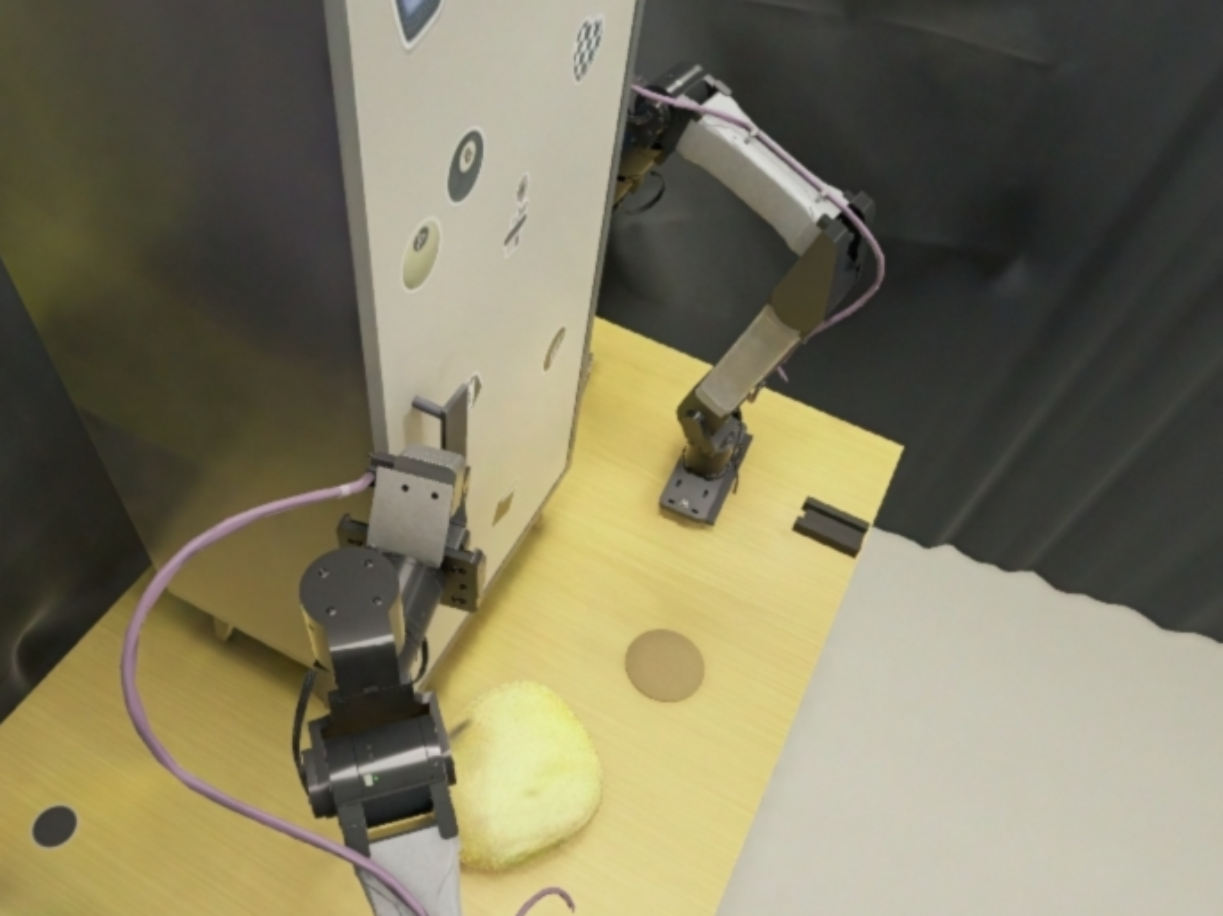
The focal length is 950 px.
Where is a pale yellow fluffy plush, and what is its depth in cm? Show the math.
Pixel: (505, 767)
Endpoints: (513, 682), (536, 858)
Size in the image = sqrt((536 - 513)^2 + (858 - 682)^2) = 177 px
Real size ≈ 18.9 cm
Distance from the camera = focal length * real size / size in the image = 950 * 18.9 / 177 = 101.4 cm
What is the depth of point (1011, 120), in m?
1.509
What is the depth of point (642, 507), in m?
1.342
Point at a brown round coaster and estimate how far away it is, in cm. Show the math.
Pixel: (653, 656)
Endpoints: (626, 665), (704, 665)
Size in the image = 704 - 626 = 78 px
Real size ≈ 10.0 cm
Distance from the camera = focal length * real size / size in the image = 950 * 10.0 / 78 = 121.8 cm
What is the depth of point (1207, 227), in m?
1.524
